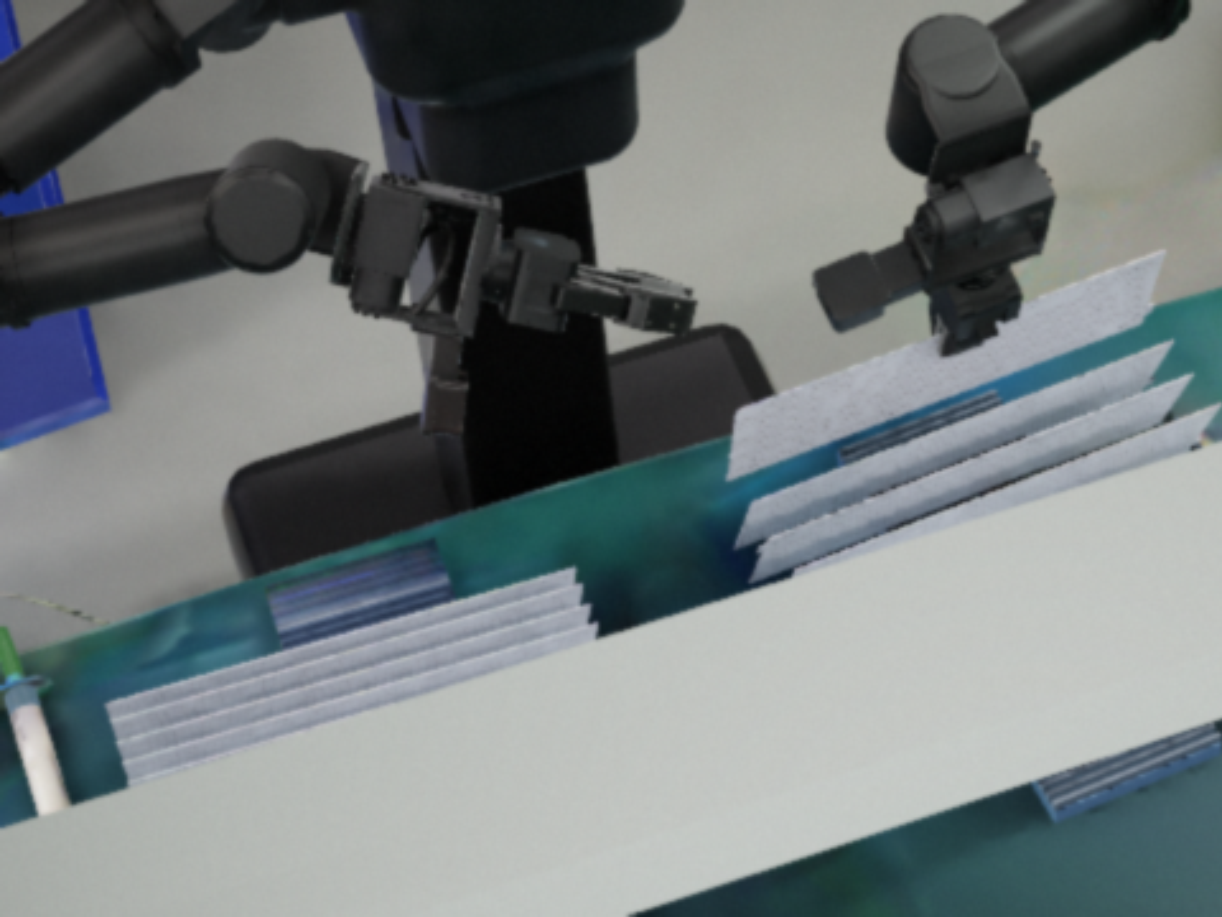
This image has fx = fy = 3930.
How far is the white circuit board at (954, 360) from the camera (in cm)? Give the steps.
Actual size ≈ 37.3 cm
Edges: (730, 446), (1155, 284)
Size in pixels = √((1155 - 730)² + (446 - 284)²) = 455 px
Distance from the camera = focal length · actual size / size in pixels = 3930 · 37.3 / 455 = 322.2 cm
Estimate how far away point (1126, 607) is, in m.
1.293
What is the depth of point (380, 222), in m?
2.780
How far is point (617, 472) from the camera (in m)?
3.270
